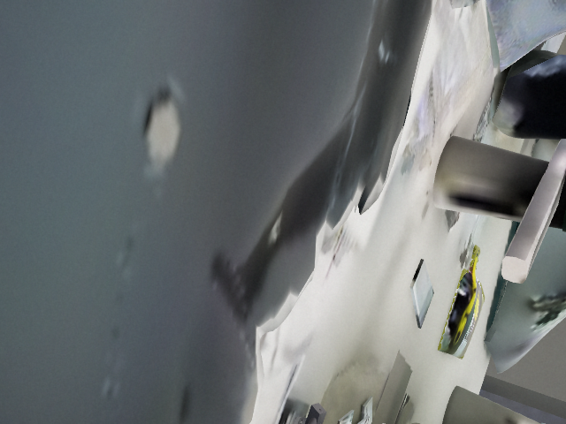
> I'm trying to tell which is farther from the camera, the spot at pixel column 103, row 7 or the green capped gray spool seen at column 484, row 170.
The green capped gray spool seen at column 484, row 170.
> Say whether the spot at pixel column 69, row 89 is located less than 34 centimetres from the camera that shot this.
Yes.
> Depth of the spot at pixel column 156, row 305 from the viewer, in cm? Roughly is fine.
24 centimetres.
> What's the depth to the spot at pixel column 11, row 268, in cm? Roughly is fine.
18 centimetres.
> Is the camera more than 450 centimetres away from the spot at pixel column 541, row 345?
No.
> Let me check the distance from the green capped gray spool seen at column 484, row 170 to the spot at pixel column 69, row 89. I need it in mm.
466 millimetres.
